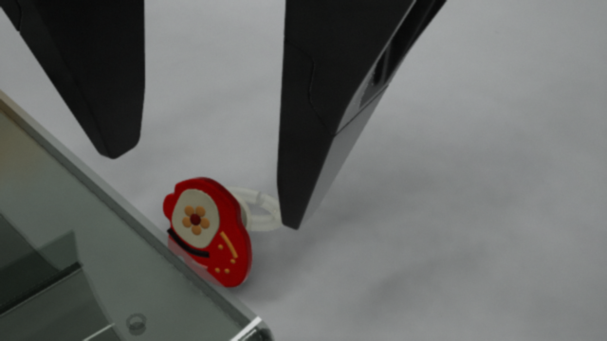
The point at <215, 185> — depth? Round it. Around 0.16 m.
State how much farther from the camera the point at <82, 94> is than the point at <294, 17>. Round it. Roughly 0.05 m.
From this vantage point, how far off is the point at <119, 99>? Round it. It's roughly 0.16 m from the lens.
